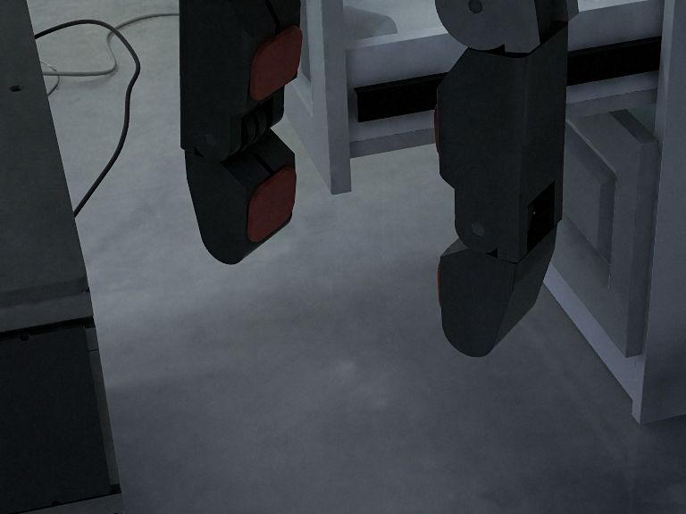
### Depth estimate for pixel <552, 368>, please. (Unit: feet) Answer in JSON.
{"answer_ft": 4.8}

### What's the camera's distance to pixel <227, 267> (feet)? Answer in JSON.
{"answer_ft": 5.3}

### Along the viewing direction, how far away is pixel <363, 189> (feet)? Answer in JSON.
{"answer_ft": 5.8}

